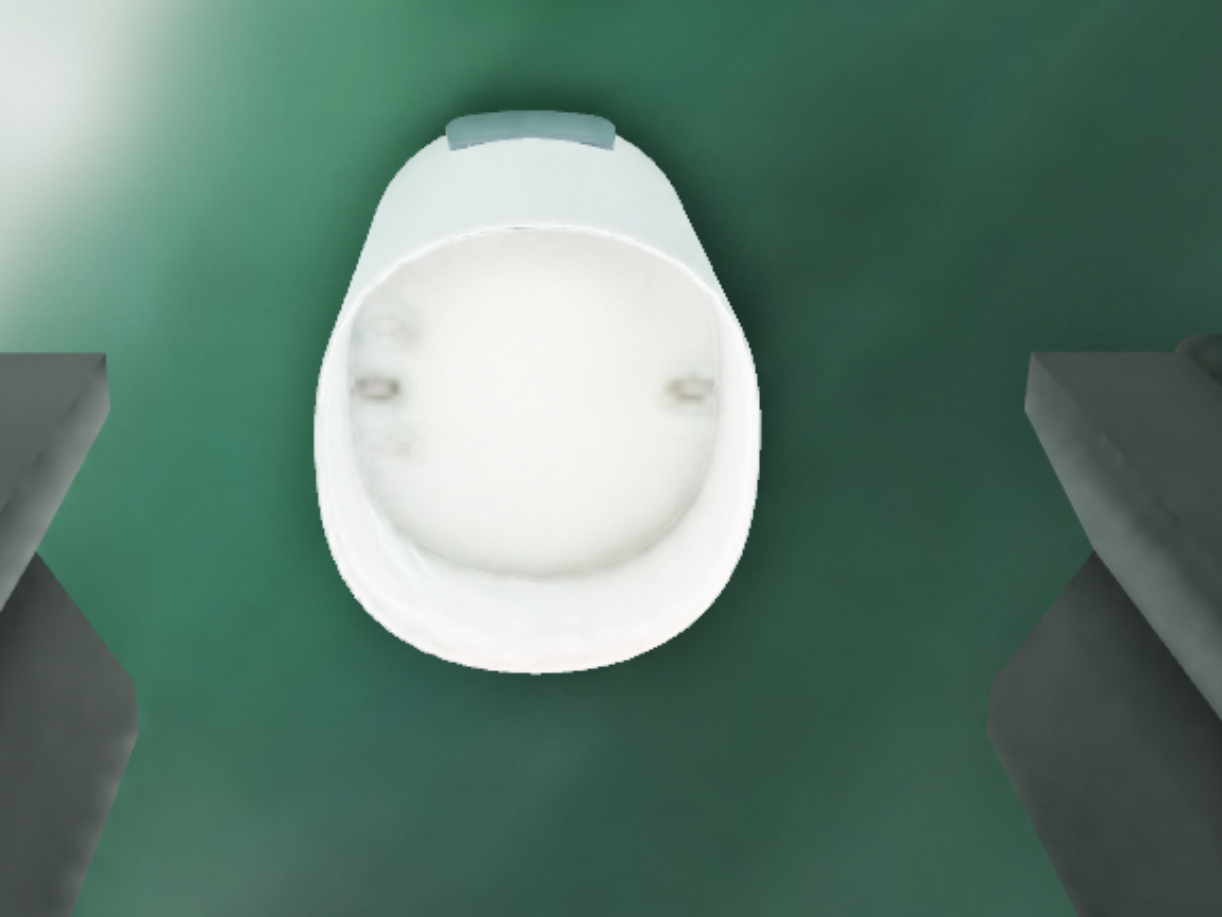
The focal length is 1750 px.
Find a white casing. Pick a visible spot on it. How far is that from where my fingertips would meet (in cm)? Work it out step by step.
Where the fingertips would meet: pixel (563, 532), depth: about 9.2 cm
White casing: pixel (452, 499), depth: about 12.2 cm
Ahead = object depth - fingertip depth = 12.2 - 9.2 = 3.0 cm
Right of the fingertips: about -0.7 cm
Down from the fingertips: about -0.1 cm
Total distance = sqrt(ahead^2 + right^2 + down^2) = sqrt(3.0^2 + (-0.7)^2 + (-0.1)^2) = 3.1 cm
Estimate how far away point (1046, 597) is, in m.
0.151
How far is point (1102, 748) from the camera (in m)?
0.081
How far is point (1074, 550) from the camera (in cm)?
14.9
